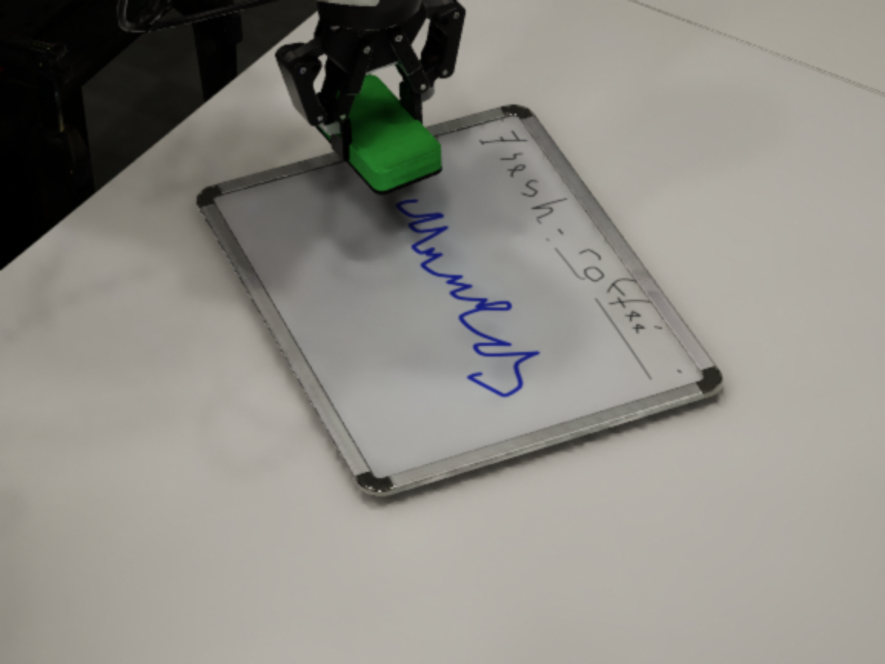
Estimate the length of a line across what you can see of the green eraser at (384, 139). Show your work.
Real size ≈ 6.1 cm
Edge pixels: (353, 170), (411, 115)
Size in pixels = √((411 − 353)² + (170 − 115)²) = 80 px
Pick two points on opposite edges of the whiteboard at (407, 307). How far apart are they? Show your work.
Real size ≈ 26.9 cm
Edge pixels: (278, 347), (625, 240)
Size in pixels = √((625 − 278)² + (347 − 240)²) = 363 px
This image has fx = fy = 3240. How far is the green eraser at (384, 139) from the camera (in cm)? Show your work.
Depth = focal length × real size ÷ size in pixels = 3240 × 6.1 ÷ 80 = 247.1 cm
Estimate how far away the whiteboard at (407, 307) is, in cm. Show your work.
Depth = focal length × real size ÷ size in pixels = 3240 × 26.9 ÷ 363 = 240.1 cm
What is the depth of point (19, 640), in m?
2.080
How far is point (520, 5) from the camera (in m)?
2.601
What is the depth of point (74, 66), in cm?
247.6
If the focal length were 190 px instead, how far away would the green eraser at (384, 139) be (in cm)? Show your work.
Depth = focal length × real size ÷ size in pixels = 190 × 6.1 ÷ 80 = 14.5 cm
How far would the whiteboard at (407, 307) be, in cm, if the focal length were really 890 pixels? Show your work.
Depth = focal length × real size ÷ size in pixels = 890 × 26.9 ÷ 363 = 66.0 cm
